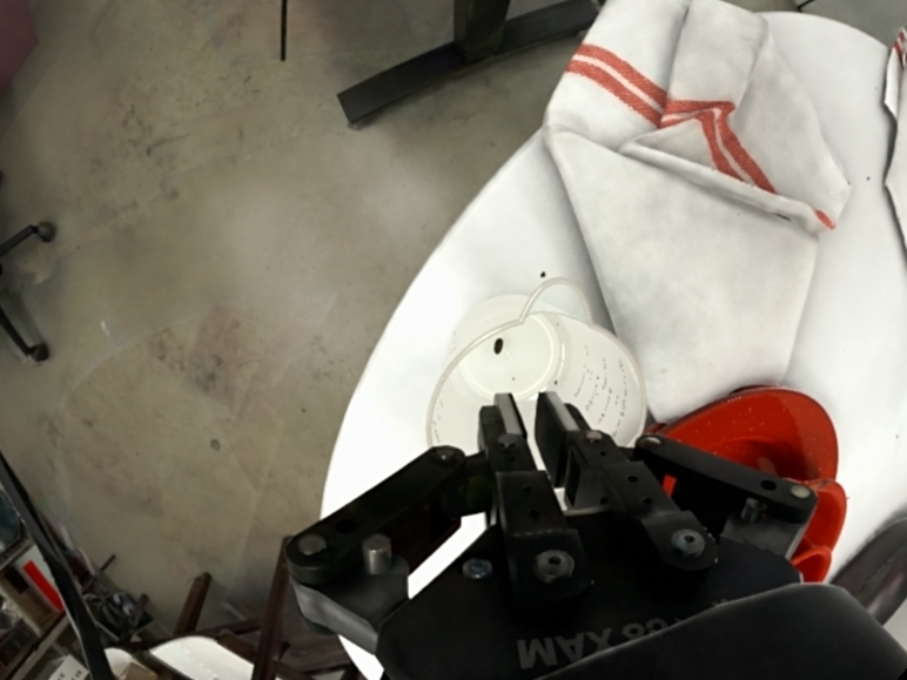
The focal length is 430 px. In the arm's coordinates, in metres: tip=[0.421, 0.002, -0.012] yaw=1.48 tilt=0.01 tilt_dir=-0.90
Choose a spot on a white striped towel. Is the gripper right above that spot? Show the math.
White striped towel: pixel (657, 180)
Where the gripper would land: (501, 360)
Gap right in the picture ≈ 0.073 m
Gap up in the picture ≈ 0.095 m
Picture right, in the arm's axes = (cos(yaw), sin(yaw)) = (cos(1.48), sin(1.48)) = (0.091, 0.996)
Picture up, in the arm's axes = (-sin(yaw), cos(yaw)) = (-0.996, 0.091)
Move = gap right × picture right + gap up × picture up = 0.073 × (0.091, 0.996) + 0.095 × (-0.996, 0.091) = (-0.088, 0.081) m
Target = tip + move = (0.421, 0.002) + (-0.088, 0.081) = (0.333, 0.083) m
Distance to move = √((-0.088)² + 0.081²) = 0.120 m
Lined up (within 0.02 m)? 0.120 ≥ 0.02, so no
